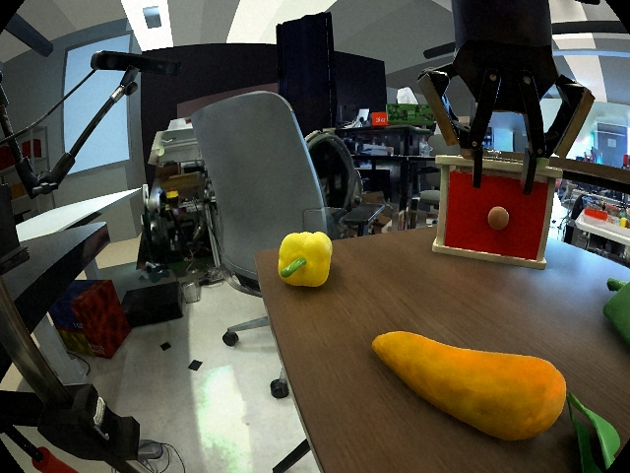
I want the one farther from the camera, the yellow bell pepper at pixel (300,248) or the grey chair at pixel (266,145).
grey chair
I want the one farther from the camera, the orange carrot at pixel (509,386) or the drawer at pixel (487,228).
drawer
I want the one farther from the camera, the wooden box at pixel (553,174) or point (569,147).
wooden box at pixel (553,174)
